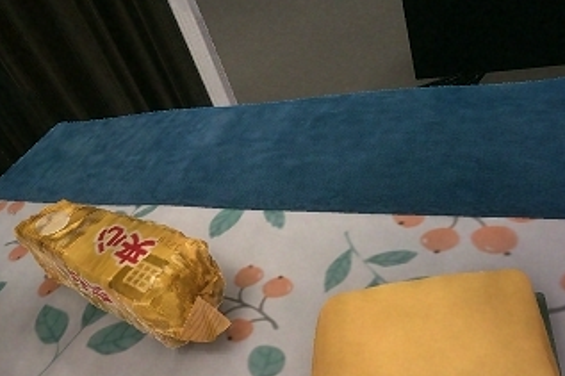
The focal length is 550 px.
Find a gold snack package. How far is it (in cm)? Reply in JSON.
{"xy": [134, 289], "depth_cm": 30.8}
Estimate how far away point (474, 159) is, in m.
0.345
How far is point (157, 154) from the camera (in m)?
0.516
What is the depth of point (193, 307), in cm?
30.8
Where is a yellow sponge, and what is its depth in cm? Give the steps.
Position in the image: (391, 334)
Edges: (312, 368), (556, 345)
Apparent size = √((556 - 312)² + (368 - 345)²) = 245 px
Actual size ≈ 10.3 cm
Depth = focal length · actual size / apparent size = 550 · 10.3 / 245 = 23.1 cm
